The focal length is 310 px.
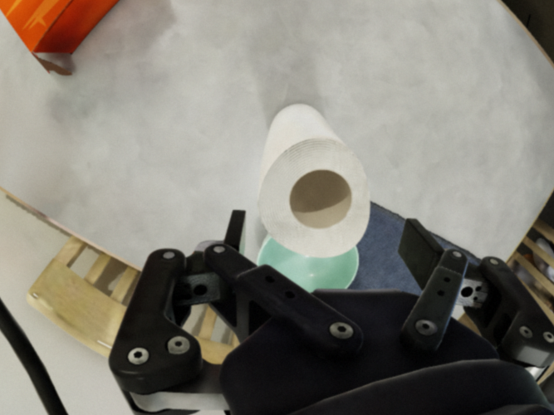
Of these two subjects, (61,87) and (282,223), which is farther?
(61,87)

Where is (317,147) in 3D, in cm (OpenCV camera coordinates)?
(2.4, -3.5, 17.5)

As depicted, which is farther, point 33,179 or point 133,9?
point 33,179

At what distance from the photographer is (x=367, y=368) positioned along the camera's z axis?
2.66 inches

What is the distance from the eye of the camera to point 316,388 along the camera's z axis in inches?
2.43

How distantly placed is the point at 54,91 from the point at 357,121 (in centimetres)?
49.4

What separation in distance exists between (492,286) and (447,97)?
1.334ft

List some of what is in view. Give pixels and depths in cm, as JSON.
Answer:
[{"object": "wooden chair", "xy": [96, 310], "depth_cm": 46.5}, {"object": "white paper towel roll", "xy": [306, 178], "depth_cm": 29.1}]

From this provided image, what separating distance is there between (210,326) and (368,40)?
57.4cm

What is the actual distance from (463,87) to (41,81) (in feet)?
2.291

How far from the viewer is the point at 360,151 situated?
1.465 feet

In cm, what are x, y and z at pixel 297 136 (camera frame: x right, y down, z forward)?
(1.3, -4.3, 18.1)

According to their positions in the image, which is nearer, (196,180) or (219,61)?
(219,61)

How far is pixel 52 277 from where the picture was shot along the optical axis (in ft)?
1.442

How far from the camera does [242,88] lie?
1.339 feet

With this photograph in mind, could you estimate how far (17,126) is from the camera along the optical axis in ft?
1.336

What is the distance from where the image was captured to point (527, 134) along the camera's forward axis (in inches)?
16.90

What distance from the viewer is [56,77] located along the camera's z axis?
1.253ft
